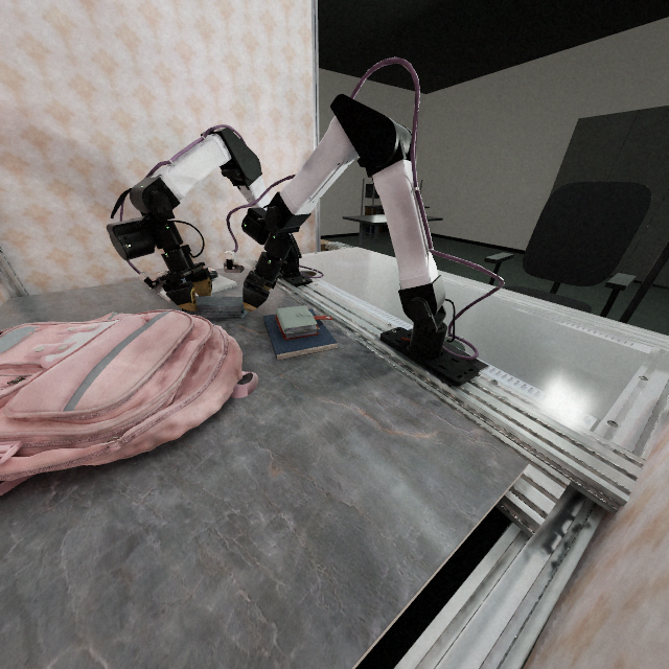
[request] how much farther is the dark blue book near (280, 353) compared to the pink backpack near (118, 394)
Answer in millimeters. Reply in plain English.
[reply] The dark blue book near (280, 353) is farther by 187 mm.
[request] the depth at the surface at (442, 373) in millimeters? Reply in plain English.
[reply] 466 mm from the camera.
[request] Please verify whether the lens is less than 1000 mm from the surface at (296, 345).
[reply] Yes
[request] Compute the depth of the surface at (47, 410) in camera coordinates. Answer in millimeters. Reply in plain English.
[reply] It's about 292 mm away.
[request] How much distance separates the camera from the green wallet near (287, 321) in millimeters? Reply in plain English.
[reply] Looks like 559 mm.
